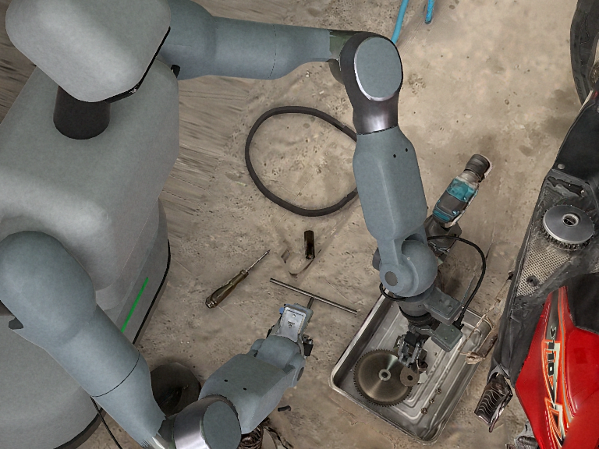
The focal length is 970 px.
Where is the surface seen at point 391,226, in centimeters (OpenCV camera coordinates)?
(15.0, 0.3, 158.8)

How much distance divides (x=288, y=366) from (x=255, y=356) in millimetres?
64

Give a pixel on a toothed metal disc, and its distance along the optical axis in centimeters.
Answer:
(372, 369), 200.1 centimeters

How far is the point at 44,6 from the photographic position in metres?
1.023

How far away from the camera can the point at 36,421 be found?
1652 mm

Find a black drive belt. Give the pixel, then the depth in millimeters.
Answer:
(262, 187), 2196 millimeters

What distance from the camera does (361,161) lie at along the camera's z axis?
1582 mm

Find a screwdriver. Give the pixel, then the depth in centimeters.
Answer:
(222, 295), 204.3 centimeters

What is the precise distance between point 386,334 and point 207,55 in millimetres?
849

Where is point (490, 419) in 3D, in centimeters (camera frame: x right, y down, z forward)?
(30.4, 31.0, 154.5)

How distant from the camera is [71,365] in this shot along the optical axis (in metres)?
1.263

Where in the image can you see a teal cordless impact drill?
(443, 217)

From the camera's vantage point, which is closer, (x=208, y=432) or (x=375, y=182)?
(x=208, y=432)

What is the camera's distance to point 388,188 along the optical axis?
157.0 cm

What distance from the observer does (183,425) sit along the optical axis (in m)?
1.349

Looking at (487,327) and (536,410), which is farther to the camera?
(487,327)

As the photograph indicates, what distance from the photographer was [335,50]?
60.71 inches

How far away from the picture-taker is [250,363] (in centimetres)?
160.5

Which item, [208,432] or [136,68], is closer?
[136,68]

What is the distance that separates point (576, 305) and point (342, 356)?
0.614m

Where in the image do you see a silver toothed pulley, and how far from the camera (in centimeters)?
(583,231), 185.8 centimeters

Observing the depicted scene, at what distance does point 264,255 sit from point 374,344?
0.307 meters
